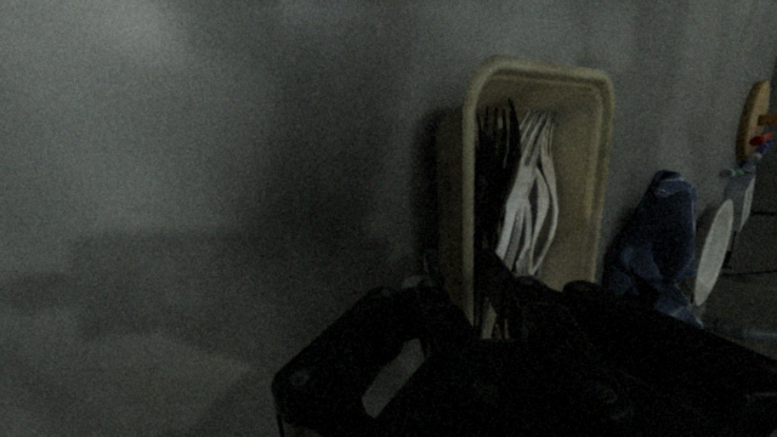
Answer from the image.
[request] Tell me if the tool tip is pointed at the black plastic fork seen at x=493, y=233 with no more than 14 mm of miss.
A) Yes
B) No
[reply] B
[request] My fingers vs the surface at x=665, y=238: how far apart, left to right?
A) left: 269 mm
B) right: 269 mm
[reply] B
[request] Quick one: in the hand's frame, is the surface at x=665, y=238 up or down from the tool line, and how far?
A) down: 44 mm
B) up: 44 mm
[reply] A
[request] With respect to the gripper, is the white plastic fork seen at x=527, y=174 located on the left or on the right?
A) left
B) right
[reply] B
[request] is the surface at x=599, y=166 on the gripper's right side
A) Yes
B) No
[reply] A
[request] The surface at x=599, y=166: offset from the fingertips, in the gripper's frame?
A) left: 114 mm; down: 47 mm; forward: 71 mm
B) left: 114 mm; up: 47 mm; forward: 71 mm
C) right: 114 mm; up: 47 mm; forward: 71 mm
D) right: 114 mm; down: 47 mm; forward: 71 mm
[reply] C
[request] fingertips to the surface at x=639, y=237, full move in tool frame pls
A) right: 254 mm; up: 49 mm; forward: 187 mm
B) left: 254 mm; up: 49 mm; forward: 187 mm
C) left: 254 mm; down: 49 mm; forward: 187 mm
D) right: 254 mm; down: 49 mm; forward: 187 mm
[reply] D
